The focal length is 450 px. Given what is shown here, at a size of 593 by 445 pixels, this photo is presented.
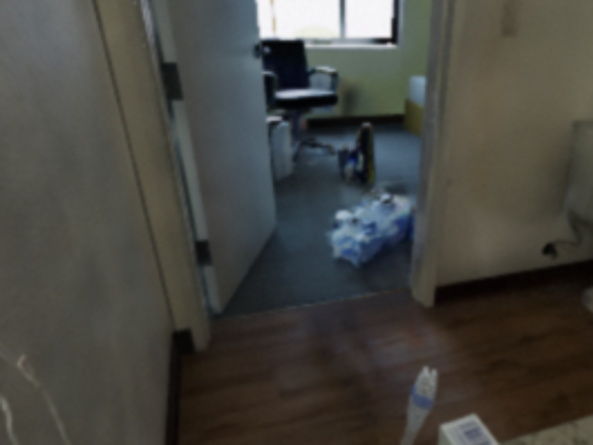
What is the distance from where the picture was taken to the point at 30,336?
0.609 metres

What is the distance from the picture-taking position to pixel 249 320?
1908mm

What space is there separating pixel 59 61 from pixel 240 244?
1236 mm

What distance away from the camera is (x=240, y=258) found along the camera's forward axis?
208.5cm

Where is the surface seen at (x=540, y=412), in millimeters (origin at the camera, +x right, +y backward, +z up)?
(829, -1311, -637)

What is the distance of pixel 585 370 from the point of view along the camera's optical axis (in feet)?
4.760

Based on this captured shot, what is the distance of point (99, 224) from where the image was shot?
100.4cm

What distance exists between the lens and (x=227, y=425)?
1425 millimetres

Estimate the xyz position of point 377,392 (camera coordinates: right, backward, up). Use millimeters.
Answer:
(306, -1475, -597)

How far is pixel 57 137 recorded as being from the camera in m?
0.839

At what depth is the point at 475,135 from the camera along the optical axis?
1.584m

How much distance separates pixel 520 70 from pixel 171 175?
1.241m

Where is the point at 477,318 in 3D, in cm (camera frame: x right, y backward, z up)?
(81.0, -177.9, -42.3)

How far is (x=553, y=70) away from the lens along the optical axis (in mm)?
1527
